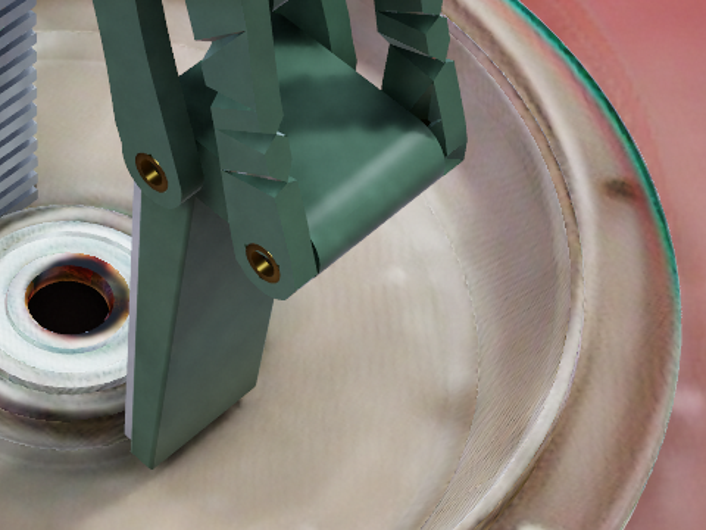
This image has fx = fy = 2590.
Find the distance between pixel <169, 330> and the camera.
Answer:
about 14.3 inches
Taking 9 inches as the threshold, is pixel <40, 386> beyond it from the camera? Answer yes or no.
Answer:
yes
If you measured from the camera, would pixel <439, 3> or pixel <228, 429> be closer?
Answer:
pixel <439, 3>
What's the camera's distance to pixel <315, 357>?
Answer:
about 16.4 inches
